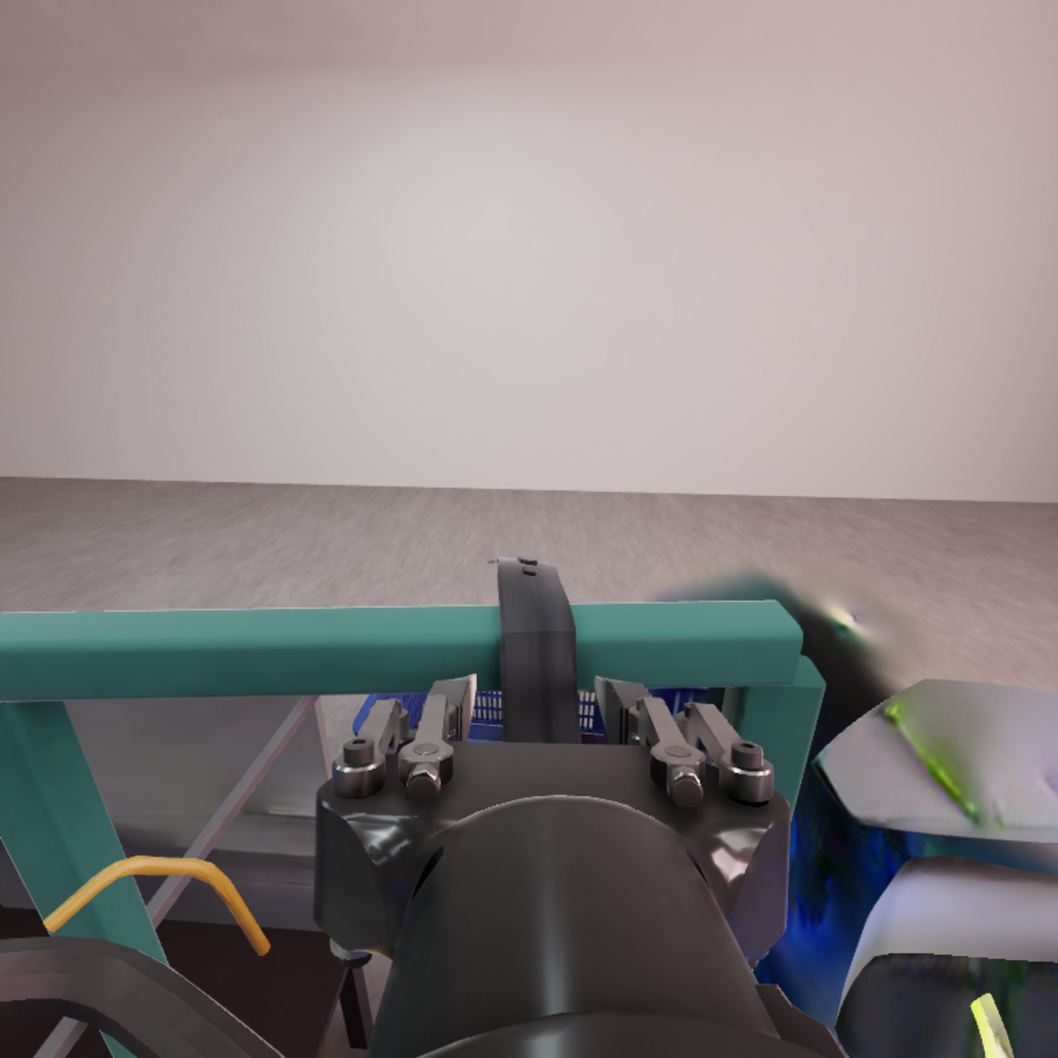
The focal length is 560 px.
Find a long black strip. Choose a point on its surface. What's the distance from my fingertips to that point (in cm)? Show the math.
Where the fingertips would meet: at (535, 682), depth ≈ 22.5 cm
Long black strip: at (524, 706), depth ≈ 22.2 cm
Forward = object depth - fingertip depth = 22.2 - 22.5 = -0.3 cm
Right of the fingertips ≈ -0.5 cm
Down from the fingertips ≈ 0.9 cm
Distance = √(forward² + right² + down²) = √((-0.3)² + (-0.5)² + 0.9²) = 1.1 cm
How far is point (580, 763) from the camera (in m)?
0.123
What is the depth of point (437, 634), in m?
0.232
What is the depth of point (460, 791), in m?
0.109
